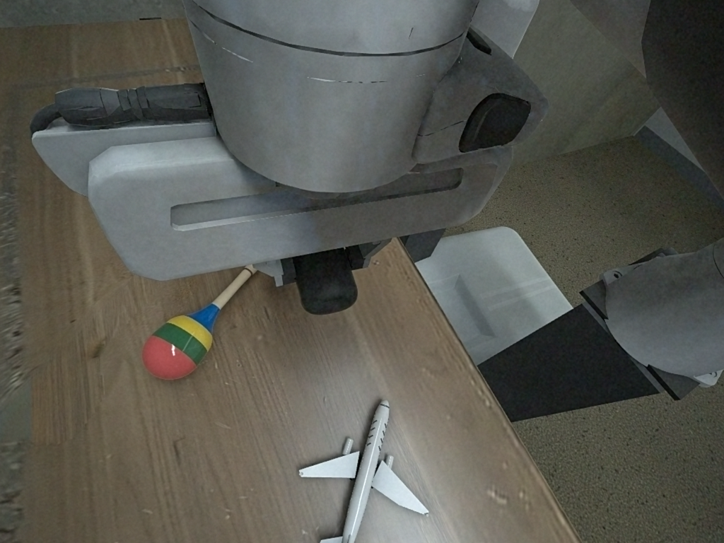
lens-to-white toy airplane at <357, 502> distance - 294 mm.
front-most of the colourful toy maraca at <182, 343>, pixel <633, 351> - The colourful toy maraca at <182, 343>.
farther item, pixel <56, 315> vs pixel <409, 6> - Pixel <56, 315>.
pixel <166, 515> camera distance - 293 mm.
